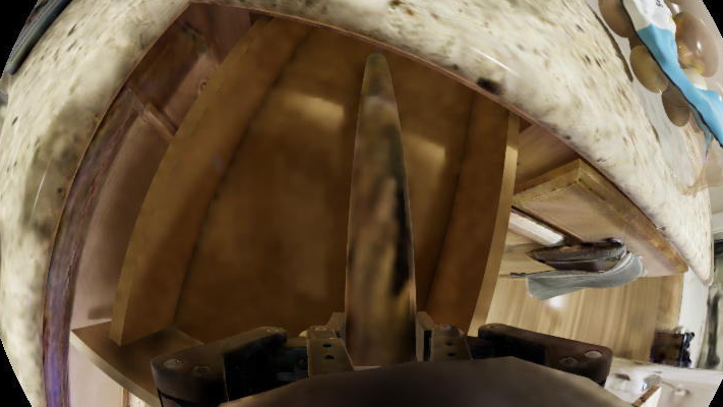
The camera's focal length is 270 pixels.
tool tip to the drawer at <599, 207> - 0.285 meters
the grey towel at <584, 269> left/right from fingers - 0.377 meters to the right
the grey towel at <584, 269> forward offset from the fingertips along the gripper's pointing direction - 0.226 meters
